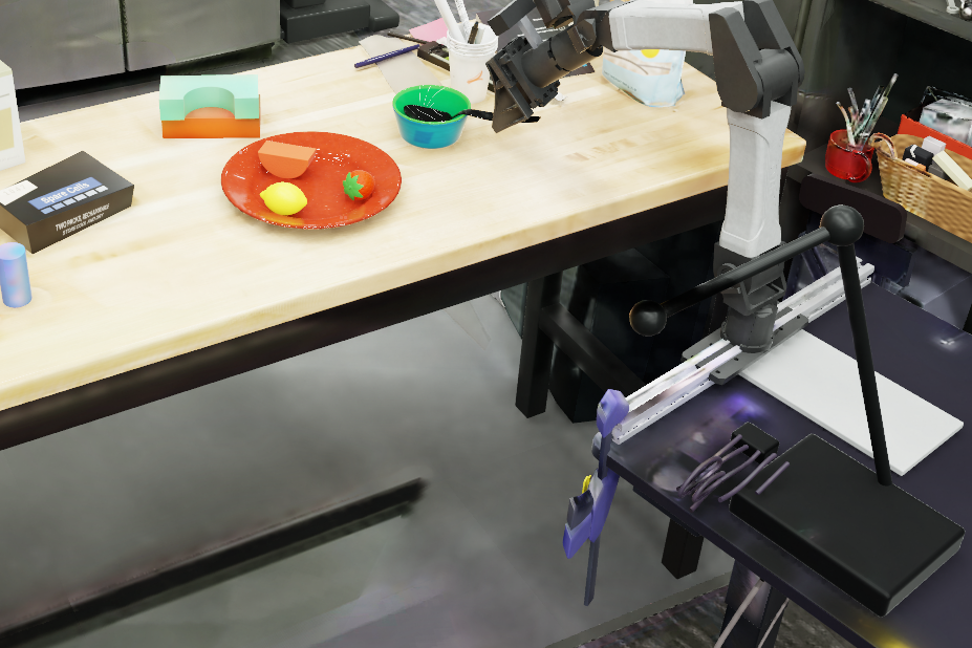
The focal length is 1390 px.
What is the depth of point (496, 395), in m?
3.139
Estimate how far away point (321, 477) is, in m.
2.906
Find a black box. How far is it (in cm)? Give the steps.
Pixel: (55, 194)
Opposite edges: (1, 229), (117, 173)
Size in the image = √((117 - 1)² + (229 - 173)²) = 129 px
Actual size ≈ 17.8 cm
Distance from the camera = focal length × actual size / size in the image = 1390 × 17.8 / 129 = 191.8 cm
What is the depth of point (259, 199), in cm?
197.9
